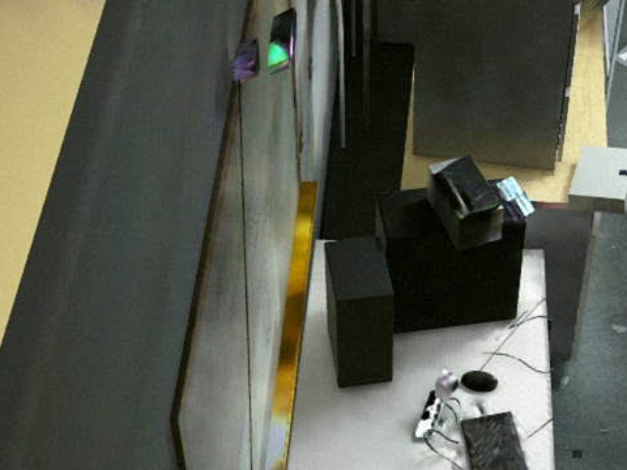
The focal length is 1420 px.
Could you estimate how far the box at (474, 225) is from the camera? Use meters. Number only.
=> 3.85
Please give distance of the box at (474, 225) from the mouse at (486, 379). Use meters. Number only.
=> 0.50
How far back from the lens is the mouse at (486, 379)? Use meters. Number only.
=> 4.07
